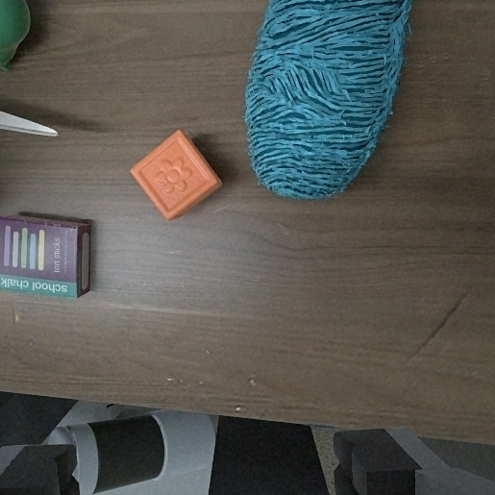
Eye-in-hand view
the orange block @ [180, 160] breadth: 5.5cm
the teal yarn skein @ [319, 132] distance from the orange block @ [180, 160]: 11.1cm
